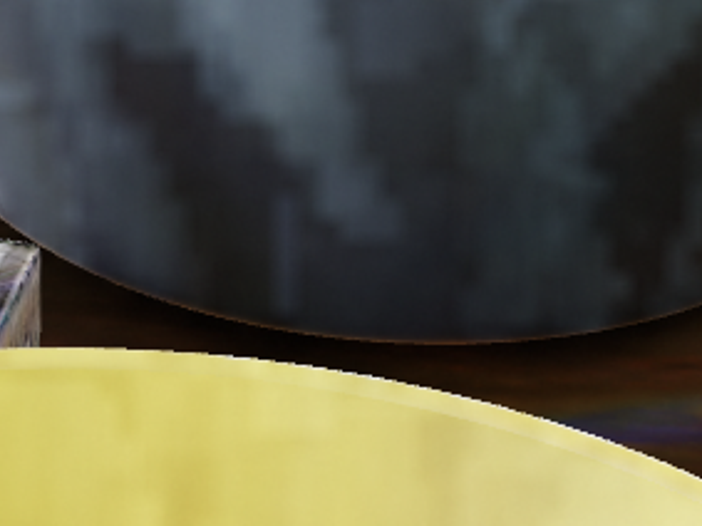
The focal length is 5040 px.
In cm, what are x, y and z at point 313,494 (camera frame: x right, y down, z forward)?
(-0.3, 2.2, 46.9)

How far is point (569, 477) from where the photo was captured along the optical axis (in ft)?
1.510

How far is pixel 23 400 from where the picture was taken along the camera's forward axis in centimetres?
46.9

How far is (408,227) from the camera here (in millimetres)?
576

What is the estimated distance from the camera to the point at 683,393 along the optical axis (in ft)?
1.935

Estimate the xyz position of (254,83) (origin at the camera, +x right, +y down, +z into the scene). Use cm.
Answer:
(-1.1, -2.0, 55.9)

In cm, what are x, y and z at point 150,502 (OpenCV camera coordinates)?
(-1.9, 2.2, 47.1)

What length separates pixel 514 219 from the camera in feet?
1.888

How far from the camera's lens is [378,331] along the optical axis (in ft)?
1.938

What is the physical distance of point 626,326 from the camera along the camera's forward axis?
602 mm

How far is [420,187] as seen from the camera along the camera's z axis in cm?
57.0

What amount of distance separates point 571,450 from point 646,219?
0.407 feet

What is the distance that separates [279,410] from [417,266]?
0.114 meters

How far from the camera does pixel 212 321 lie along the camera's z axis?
1.966ft
